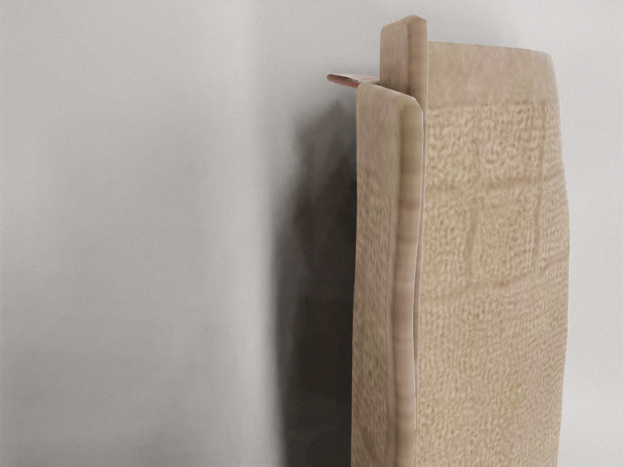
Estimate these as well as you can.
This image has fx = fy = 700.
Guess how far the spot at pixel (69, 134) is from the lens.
About 12.0 cm from the camera.
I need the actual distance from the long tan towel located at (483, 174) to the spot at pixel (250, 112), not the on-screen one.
approx 7.4 cm
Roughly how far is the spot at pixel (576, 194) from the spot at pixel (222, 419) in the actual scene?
Roughly 21.0 cm in a straight line.
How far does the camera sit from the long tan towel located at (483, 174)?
The camera is 19.2 cm from the long tan towel located at (483, 174).
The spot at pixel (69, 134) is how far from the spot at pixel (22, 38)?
My estimate is 1.7 cm.
